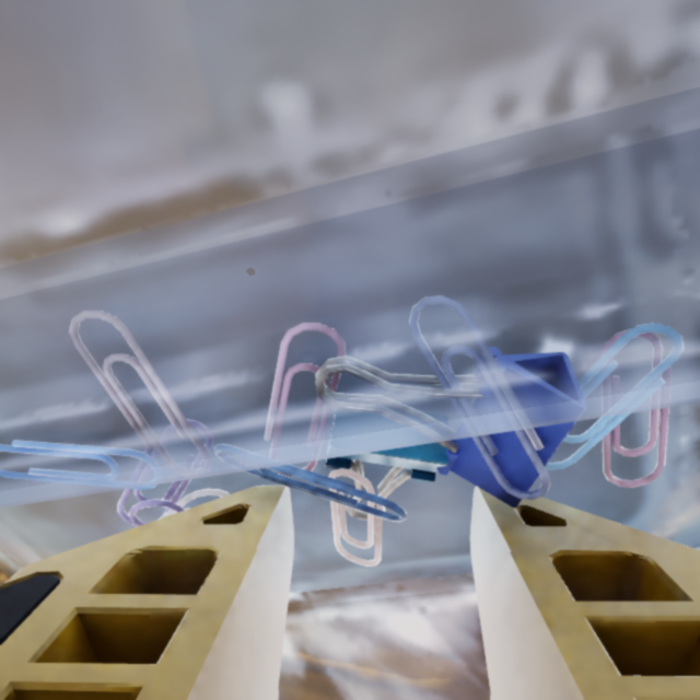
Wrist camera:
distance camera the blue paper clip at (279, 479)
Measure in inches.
It's roughly 3.6 in from the lens.

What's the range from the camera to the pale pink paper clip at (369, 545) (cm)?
Looks like 10.0 cm.

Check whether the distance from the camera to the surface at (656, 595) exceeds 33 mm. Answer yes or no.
Yes.

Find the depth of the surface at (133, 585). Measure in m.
It's roughly 0.077 m from the lens.

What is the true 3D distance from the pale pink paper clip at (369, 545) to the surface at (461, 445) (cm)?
Approximately 2.8 cm.

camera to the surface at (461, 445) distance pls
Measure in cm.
I'd estimate 8.3 cm.

